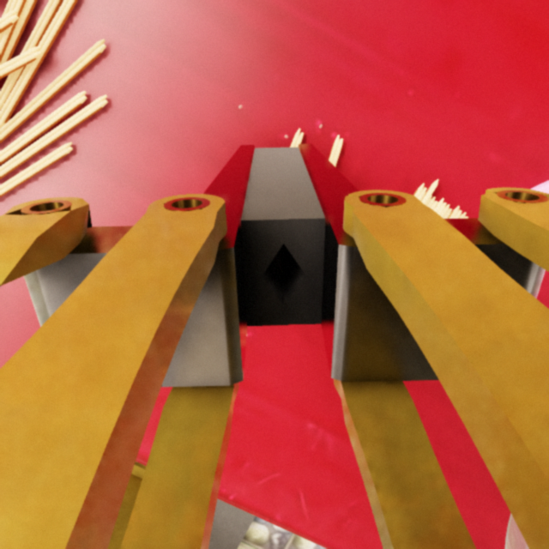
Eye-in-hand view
Query: In the direction the gripper is pointing, how far off is the pale wooden stick at (x=47, y=159)? Reply in plain English.
Result: Approximately 8 mm.
Query: lateral/vertical alignment correction for the pale wooden stick at (x=47, y=159)
Reply in plain English.
Result: Slide 74 mm to the left and 6 mm up.
Query: how far the spot at (x=14, y=91) from gripper fingers
Reply in plain English.
Result: roughly 87 mm
Query: Which way, up or down in the wrist camera picture, should the jaws move so they point straight at the spot at (x=35, y=62)? Reply in plain English.
Result: Go up to aim at the spot at (x=35, y=62).
Query: hand lined up w/ the spot at (x=56, y=140) to within 40 mm?
Result: no
